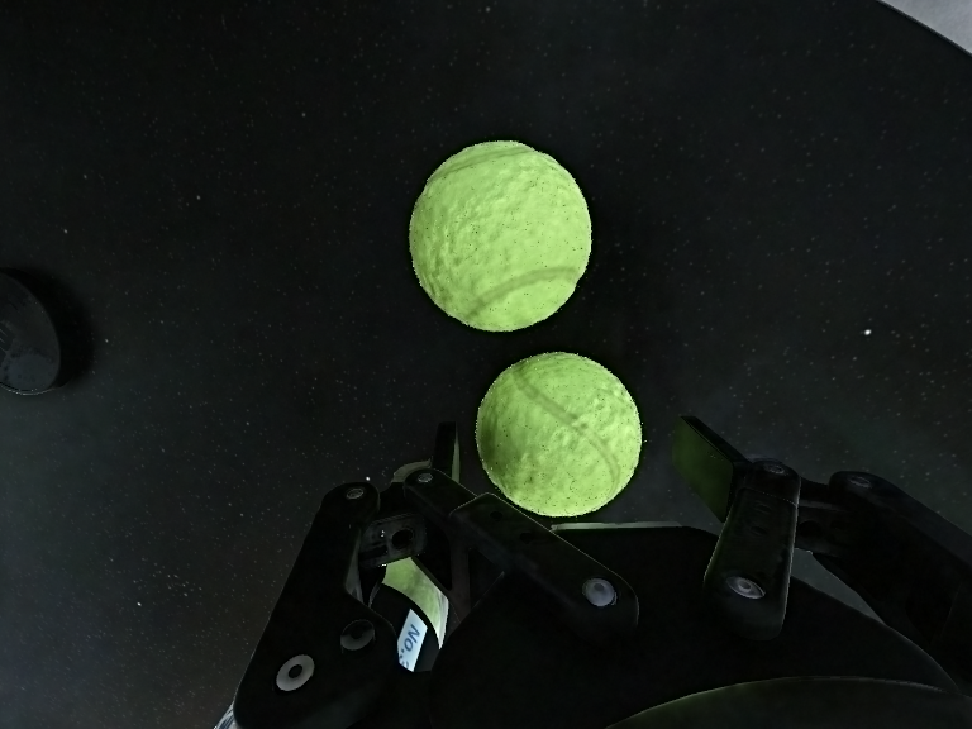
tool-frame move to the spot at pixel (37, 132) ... 26.7 cm left, then 13.3 cm up, then 8.4 cm forward
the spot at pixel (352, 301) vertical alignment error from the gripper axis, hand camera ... 4.8 cm up
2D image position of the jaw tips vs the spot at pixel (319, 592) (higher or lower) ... higher
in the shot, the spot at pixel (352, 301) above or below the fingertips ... above
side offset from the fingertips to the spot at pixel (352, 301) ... 10.0 cm left
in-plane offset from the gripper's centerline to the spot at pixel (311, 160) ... 11.4 cm left, then 11.5 cm up
